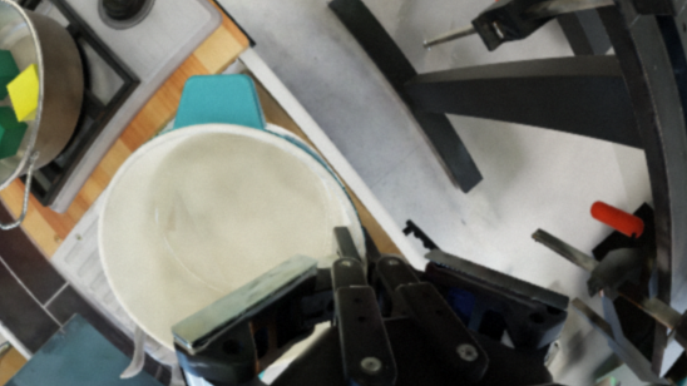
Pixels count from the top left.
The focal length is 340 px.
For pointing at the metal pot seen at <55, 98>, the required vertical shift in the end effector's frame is up.
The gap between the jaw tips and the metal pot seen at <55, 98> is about 7.5 inches.
